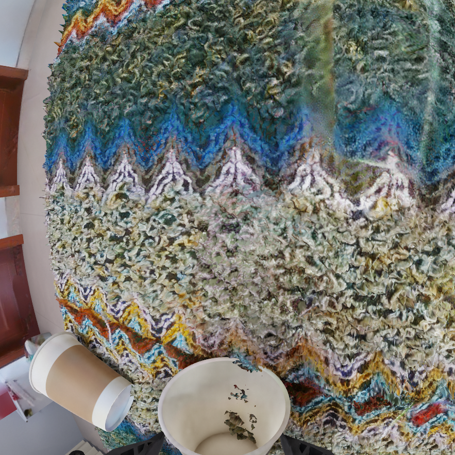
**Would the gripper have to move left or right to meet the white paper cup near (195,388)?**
I'd say left.

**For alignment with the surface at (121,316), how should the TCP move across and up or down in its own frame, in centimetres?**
It's 8.2 cm to the left and 7.0 cm up.

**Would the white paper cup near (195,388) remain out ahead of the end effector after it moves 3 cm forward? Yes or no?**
No

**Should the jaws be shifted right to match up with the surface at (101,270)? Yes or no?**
No

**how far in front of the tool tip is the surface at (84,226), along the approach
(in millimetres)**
The surface at (84,226) is 39 mm ahead.

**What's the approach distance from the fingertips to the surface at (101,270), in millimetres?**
Estimated 43 mm.

